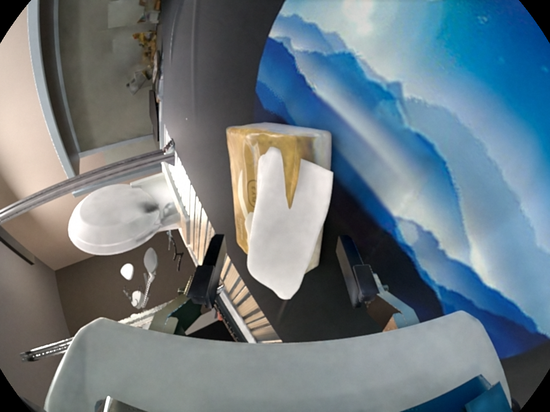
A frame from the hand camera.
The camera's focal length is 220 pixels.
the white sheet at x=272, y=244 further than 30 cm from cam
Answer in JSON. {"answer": false}
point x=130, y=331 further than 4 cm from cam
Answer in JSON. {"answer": true}
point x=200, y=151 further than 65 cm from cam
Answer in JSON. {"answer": false}
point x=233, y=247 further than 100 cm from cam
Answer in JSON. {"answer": false}
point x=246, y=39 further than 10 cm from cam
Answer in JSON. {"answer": true}
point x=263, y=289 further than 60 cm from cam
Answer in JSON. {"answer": false}
